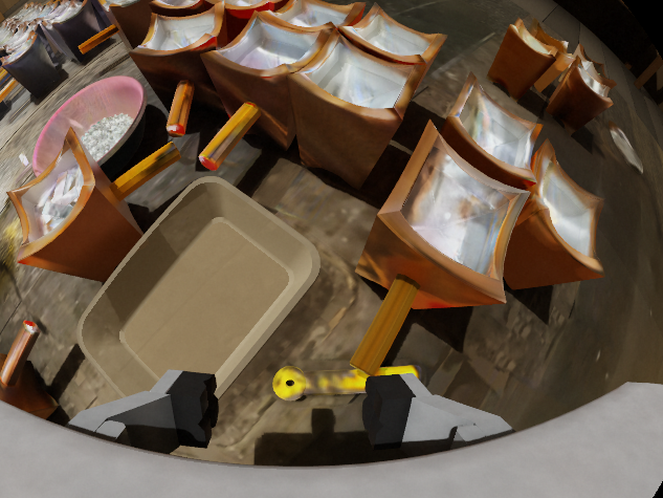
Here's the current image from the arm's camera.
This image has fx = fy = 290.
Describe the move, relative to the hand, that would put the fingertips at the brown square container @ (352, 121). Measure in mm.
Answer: right: 47 millimetres, up: 137 millimetres, forward: 131 millimetres
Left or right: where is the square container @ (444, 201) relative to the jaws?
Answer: right
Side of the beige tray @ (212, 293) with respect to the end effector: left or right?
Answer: left
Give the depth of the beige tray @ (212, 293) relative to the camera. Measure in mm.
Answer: roughly 268 millimetres
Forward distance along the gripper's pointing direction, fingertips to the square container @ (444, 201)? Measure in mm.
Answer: roughly 116 millimetres
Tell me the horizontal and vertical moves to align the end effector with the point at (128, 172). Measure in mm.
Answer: left: 149 millimetres, up: 111 millimetres
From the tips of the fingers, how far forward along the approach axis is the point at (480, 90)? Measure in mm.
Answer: roughly 134 millimetres
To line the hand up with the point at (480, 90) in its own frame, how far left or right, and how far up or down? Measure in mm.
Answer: right: 176 millimetres, up: 191 millimetres
